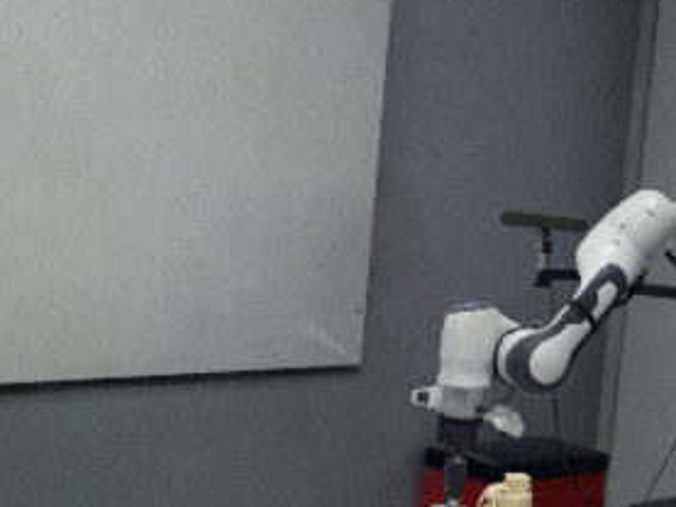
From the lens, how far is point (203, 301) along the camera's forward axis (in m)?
3.564

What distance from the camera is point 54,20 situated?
3.217 metres

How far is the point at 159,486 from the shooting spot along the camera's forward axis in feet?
11.690

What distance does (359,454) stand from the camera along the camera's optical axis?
401.2 cm

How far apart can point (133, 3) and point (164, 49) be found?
0.134 m

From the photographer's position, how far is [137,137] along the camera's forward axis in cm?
338.9

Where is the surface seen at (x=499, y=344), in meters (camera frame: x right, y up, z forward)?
(0.261, -0.148, 2.293)

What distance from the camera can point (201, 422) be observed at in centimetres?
362.9

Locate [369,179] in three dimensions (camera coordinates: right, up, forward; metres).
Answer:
(0.087, 0.201, 3.892)

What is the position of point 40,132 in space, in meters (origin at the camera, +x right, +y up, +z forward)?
(-0.657, 0.265, 3.220)

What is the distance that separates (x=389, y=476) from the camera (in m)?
4.100

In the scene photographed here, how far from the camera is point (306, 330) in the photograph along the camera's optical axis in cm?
379.7

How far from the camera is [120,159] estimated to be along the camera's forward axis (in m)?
3.364
